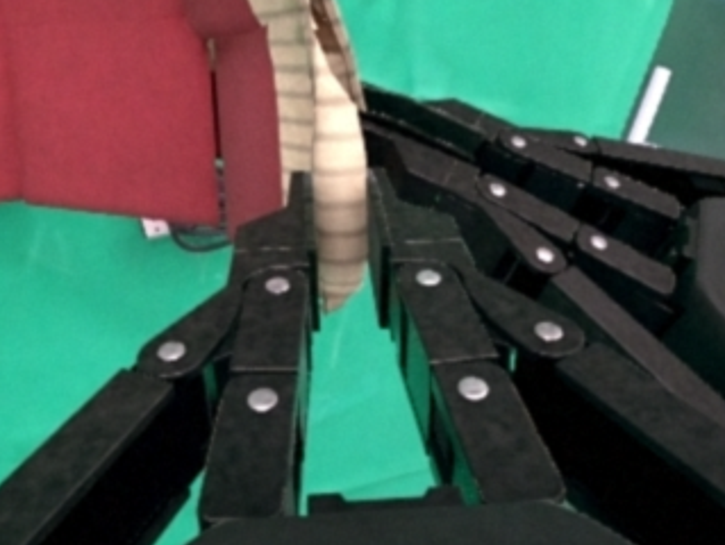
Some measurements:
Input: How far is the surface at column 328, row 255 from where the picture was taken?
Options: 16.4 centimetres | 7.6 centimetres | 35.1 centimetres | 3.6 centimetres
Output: 16.4 centimetres
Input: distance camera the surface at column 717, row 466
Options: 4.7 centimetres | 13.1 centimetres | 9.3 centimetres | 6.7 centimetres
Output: 9.3 centimetres
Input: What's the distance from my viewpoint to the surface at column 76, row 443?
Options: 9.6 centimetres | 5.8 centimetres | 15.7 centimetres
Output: 9.6 centimetres
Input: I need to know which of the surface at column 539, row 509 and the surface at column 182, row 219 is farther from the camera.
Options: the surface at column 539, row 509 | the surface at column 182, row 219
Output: the surface at column 182, row 219
